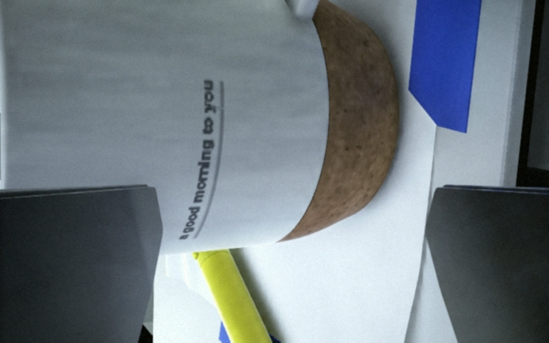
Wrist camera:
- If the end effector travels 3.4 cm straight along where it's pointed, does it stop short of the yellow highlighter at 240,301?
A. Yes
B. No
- A. Yes
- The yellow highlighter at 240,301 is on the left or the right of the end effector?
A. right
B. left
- B. left
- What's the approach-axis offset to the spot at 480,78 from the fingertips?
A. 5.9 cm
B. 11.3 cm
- A. 5.9 cm
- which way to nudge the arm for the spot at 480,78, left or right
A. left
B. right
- B. right
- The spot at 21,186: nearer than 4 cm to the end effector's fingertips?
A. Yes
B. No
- B. No
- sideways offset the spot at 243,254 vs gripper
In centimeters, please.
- Left by 1.9 cm.
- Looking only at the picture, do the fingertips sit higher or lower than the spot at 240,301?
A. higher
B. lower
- A. higher
